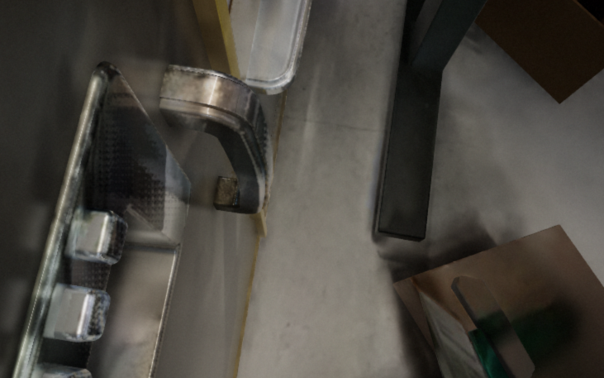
Query: Could you estimate how far the surface at (x=510, y=212) is from the camera?
Result: about 79.0 cm
Query: Depth estimate for the surface at (x=485, y=240), please.
Result: about 77.8 cm
Query: I want to know how far the surface at (x=117, y=168) is from the camera.
Result: about 13.9 cm
Query: distance camera the surface at (x=468, y=19)
Result: about 65.0 cm
Query: how far apart the surface at (x=510, y=212) and the surface at (x=154, y=87)
Result: about 71.9 cm
Query: How far does the surface at (x=117, y=168) sit from the surface at (x=7, y=141)?
Result: about 4.7 cm
Query: What's the additional depth of the surface at (x=569, y=12) compared with the surface at (x=7, y=141)?
Result: about 61.3 cm
